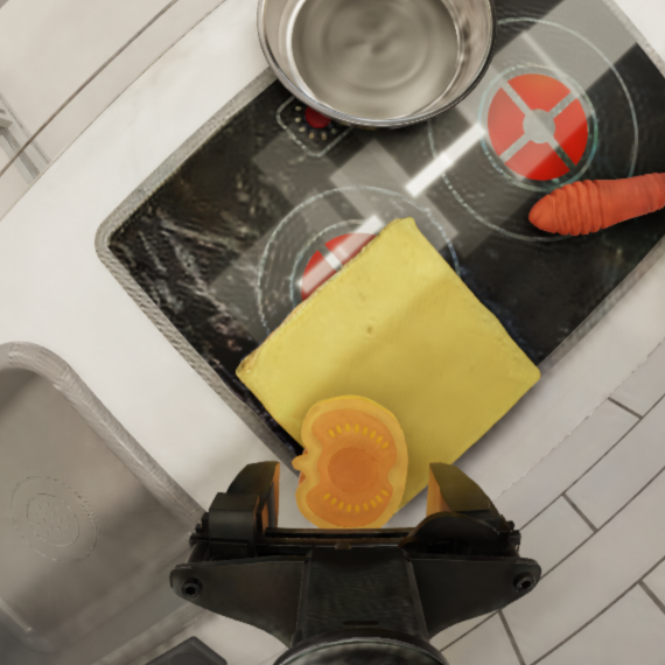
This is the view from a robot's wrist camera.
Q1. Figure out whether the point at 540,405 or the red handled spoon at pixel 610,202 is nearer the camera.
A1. the red handled spoon at pixel 610,202

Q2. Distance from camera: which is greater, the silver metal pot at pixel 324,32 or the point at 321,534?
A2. the silver metal pot at pixel 324,32

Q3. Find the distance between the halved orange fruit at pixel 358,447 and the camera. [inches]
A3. 8.8 inches

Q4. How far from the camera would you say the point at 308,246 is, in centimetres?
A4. 24.6 centimetres

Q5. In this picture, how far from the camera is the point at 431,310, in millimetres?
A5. 244 millimetres

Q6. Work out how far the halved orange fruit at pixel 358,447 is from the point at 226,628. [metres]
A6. 0.153 metres

